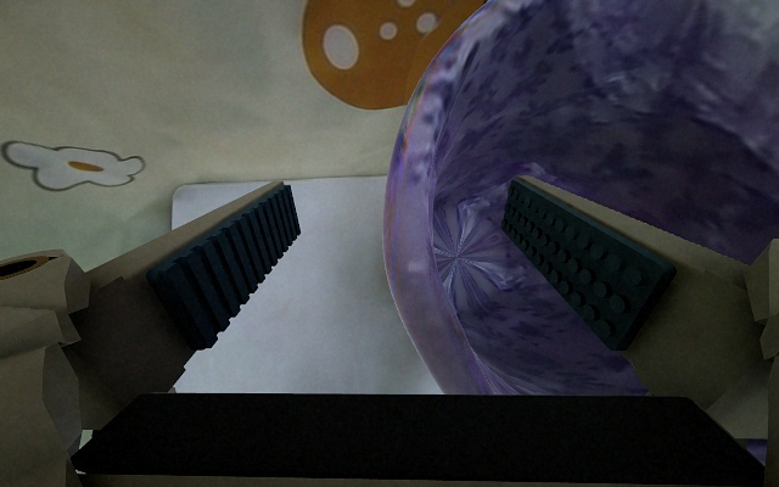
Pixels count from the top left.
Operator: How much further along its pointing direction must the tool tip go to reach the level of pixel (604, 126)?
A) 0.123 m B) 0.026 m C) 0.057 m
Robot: A
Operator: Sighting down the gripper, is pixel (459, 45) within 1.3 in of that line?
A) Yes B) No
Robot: B
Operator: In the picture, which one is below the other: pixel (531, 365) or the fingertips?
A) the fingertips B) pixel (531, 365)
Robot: B
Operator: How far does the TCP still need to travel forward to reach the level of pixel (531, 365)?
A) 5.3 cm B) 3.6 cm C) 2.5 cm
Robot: B
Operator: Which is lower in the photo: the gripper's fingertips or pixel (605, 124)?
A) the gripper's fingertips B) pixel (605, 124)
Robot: A
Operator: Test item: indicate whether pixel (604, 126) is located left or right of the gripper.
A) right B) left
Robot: A
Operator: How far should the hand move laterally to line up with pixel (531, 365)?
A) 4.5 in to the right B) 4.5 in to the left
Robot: A
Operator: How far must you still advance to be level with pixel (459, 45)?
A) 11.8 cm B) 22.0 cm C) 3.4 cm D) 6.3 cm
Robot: C
